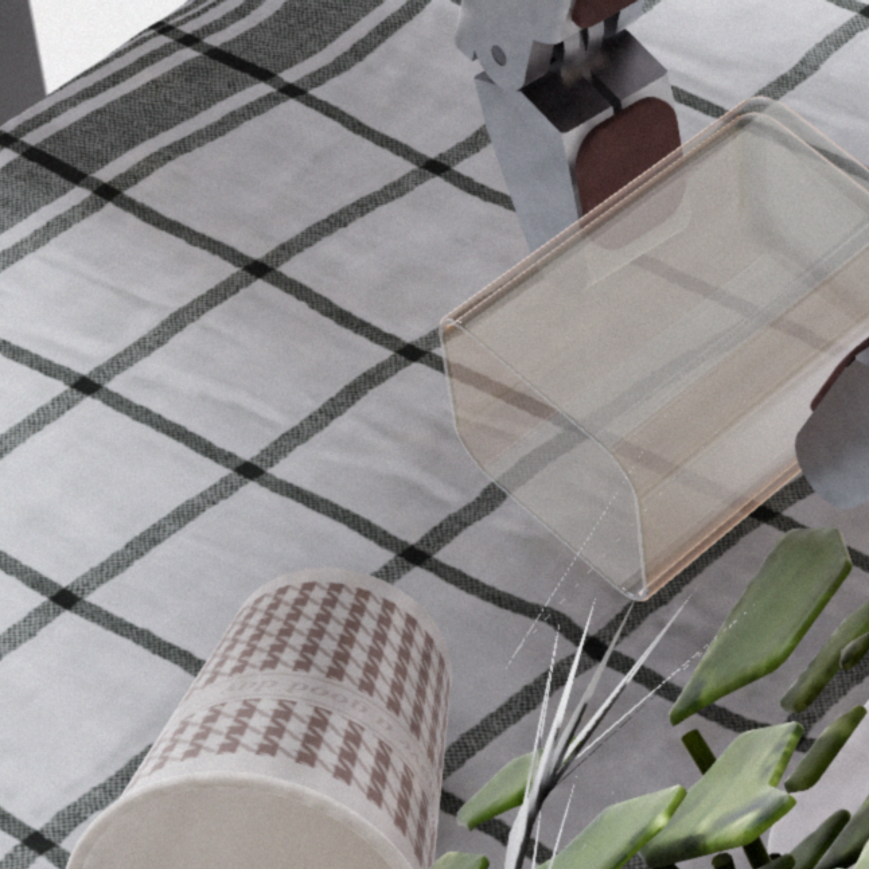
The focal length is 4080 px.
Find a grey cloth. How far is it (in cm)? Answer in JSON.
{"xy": [519, 827], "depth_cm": 37.9}
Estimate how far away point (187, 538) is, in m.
0.961
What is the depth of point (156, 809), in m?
0.853
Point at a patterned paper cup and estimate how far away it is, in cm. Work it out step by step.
Location: (324, 806)
Edge pixels: (103, 811), (437, 829)
Apparent size = sqrt((437 - 103)**2 + (829 - 811)**2) = 334 px
Real size ~ 6.9 cm
Depth = focal length * real size / apparent size = 4080 * 6.9 / 334 = 84.3 cm
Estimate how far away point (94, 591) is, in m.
0.948
